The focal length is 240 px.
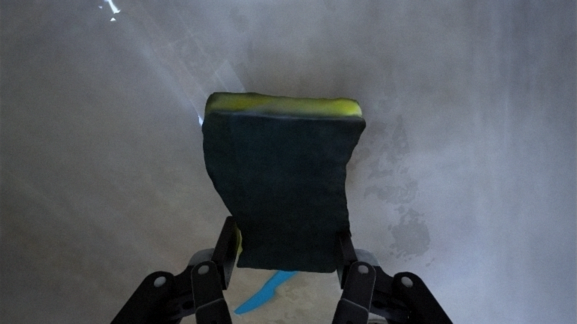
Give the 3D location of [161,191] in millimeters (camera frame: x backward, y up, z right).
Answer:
(-207, -26, -112)

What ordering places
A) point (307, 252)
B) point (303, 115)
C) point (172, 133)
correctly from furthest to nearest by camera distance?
point (172, 133) → point (307, 252) → point (303, 115)

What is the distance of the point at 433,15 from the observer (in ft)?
0.44

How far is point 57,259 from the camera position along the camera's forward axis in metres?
0.21

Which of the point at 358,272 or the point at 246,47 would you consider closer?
the point at 358,272

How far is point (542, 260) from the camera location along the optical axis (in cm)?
20.9

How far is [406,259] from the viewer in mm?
269

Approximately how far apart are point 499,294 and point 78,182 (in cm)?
47.8

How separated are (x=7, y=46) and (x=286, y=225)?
0.629 ft

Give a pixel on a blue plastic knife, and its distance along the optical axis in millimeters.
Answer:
[269,286], 289 millimeters

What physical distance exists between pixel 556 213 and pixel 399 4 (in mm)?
188

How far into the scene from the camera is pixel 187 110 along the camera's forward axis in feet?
0.54

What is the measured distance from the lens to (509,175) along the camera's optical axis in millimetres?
188

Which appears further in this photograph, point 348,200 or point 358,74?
point 348,200

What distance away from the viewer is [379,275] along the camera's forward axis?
116mm

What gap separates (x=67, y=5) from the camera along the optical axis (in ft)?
0.42

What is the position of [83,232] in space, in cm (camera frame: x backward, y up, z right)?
(-22.7, -6.7, -19.7)

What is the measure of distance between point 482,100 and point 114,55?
24.1cm
